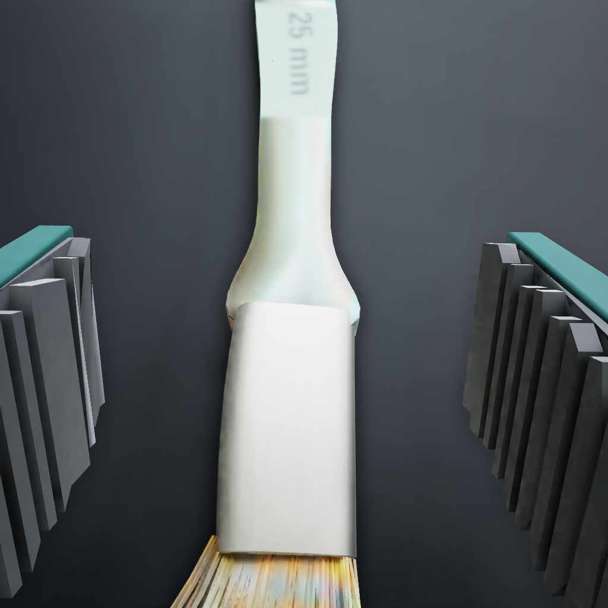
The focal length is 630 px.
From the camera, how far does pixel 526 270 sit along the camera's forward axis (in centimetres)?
6.5

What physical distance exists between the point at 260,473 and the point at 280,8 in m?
0.105

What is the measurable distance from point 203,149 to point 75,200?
2.8 cm

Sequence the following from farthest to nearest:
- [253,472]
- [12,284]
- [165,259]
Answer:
1. [165,259]
2. [253,472]
3. [12,284]

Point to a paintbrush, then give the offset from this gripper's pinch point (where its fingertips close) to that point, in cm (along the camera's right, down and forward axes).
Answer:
[299,558], offset (0.1, 3.3, 0.6)

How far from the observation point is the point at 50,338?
60mm

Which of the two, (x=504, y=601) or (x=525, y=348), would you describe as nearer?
(x=525, y=348)

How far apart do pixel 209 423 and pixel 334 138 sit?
67 mm

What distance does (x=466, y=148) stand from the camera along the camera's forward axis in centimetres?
13.6

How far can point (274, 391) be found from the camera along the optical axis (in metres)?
0.096

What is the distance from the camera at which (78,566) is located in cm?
9.7

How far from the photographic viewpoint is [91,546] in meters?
0.098

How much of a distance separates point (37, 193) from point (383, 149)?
0.073m

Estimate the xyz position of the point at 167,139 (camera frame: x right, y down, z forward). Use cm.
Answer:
(-3.0, -3.6, 13.5)

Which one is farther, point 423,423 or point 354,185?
point 354,185

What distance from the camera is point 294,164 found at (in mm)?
120

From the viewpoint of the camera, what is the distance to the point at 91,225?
0.409 feet

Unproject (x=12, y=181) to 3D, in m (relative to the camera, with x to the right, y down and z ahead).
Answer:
(-0.060, -0.025, 0.129)
